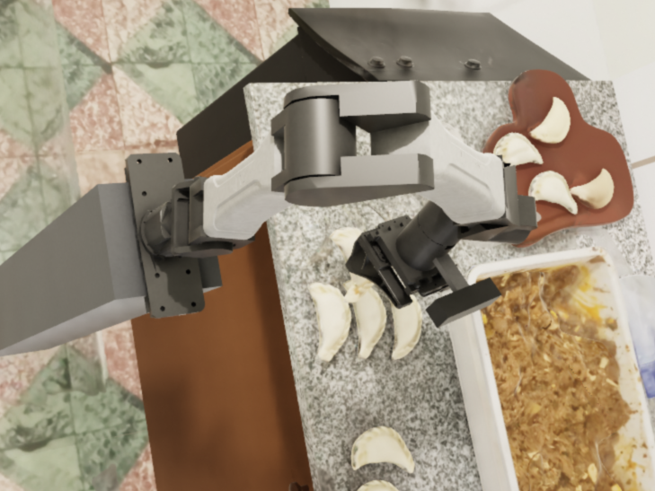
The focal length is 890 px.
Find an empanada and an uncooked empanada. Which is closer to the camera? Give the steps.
Empanada: pixel (599, 187), depth: about 144.4 cm
Uncooked empanada: pixel (329, 304), depth: about 116.2 cm
Depths: 116.2 < 144.4
Answer: uncooked empanada
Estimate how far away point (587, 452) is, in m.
1.300
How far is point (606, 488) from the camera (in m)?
1.311
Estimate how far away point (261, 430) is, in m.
1.391
